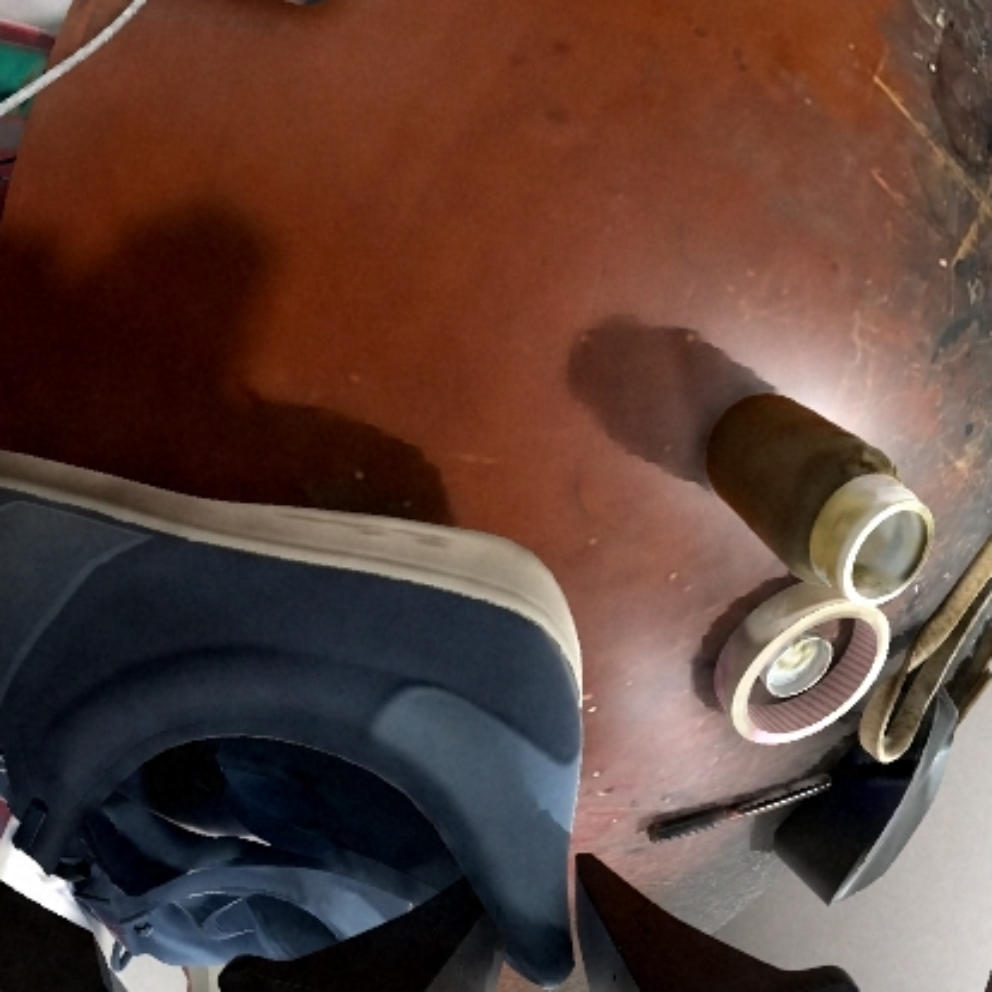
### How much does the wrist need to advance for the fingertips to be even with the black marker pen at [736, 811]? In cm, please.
Moving straight along its axis, the tool tip reaches the level of the black marker pen at [736, 811] after 20.0 centimetres.

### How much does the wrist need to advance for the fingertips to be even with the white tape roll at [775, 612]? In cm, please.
Moving straight along its axis, the tool tip reaches the level of the white tape roll at [775, 612] after 13.4 centimetres.

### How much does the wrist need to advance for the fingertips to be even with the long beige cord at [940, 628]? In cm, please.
Moving straight along its axis, the tool tip reaches the level of the long beige cord at [940, 628] after 17.1 centimetres.

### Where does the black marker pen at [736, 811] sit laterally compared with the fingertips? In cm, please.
Lining my fingers up with the black marker pen at [736, 811] takes a sideways move of 11.5 centimetres to the right.

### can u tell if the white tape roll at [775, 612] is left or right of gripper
For alignment with the white tape roll at [775, 612], the direction of travel is right.

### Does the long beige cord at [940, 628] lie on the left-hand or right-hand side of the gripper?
The lateral correction needed for the long beige cord at [940, 628] is to the right.

